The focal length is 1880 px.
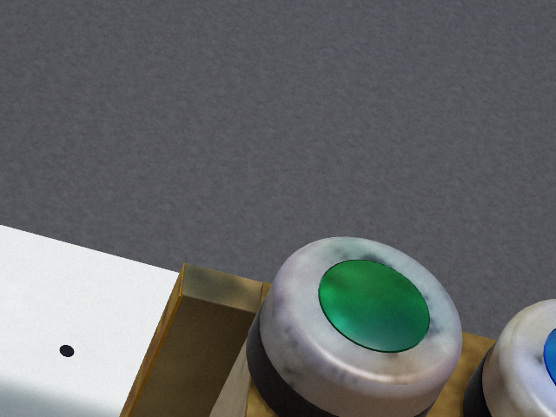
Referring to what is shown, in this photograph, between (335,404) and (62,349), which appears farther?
(62,349)

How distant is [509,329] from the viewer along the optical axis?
657 mm

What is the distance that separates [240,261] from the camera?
2408 millimetres

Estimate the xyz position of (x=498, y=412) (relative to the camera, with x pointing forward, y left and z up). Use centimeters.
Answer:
(64.7, -7.6, -7.0)

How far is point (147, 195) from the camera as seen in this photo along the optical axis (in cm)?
243.5

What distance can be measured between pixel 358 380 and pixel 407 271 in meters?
0.055

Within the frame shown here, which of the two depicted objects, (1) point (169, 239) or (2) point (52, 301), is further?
(1) point (169, 239)

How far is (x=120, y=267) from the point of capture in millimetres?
1238

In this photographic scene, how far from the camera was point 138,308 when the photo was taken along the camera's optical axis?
1.219 m

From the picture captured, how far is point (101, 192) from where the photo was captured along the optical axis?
2.412 meters

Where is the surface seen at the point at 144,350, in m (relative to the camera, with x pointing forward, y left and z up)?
(1.197, 0.085, -0.090)

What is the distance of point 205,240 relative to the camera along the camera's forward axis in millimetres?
2414

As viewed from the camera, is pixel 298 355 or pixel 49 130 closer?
pixel 298 355

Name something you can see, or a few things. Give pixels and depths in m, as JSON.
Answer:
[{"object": "green button lens", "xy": [371, 321], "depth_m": 0.634}]

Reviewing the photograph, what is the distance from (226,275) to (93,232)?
168.7 cm

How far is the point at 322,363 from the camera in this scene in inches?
24.48

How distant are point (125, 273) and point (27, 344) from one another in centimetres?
9.5

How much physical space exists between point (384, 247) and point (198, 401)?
4.20 inches
